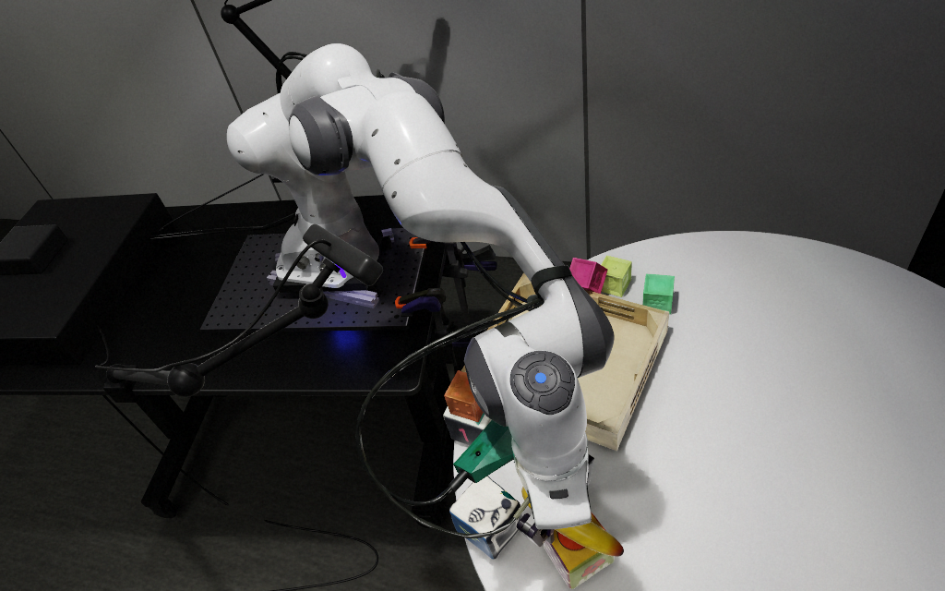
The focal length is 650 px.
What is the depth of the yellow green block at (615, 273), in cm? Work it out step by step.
Actual size ≈ 7.4 cm
Edges: (610, 294), (619, 258)
Apparent size = √((619 - 610)² + (294 - 258)²) = 37 px
Distance = focal length × actual size / apparent size = 650 × 7.4 / 37 = 130.0 cm
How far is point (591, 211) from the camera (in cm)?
224.0
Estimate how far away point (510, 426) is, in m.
0.71
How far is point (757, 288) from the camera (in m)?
1.28
